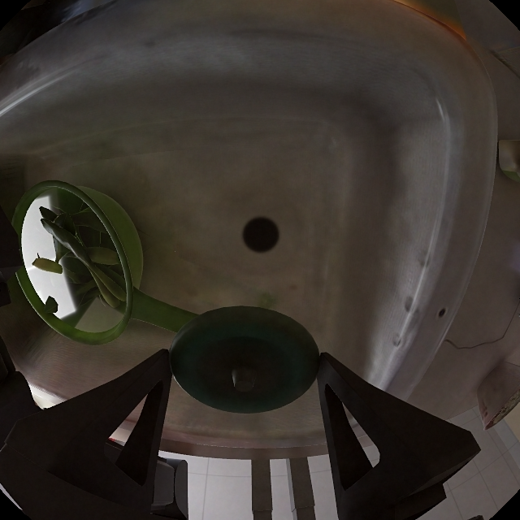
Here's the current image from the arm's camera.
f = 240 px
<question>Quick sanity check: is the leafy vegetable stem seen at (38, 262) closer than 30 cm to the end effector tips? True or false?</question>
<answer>true</answer>
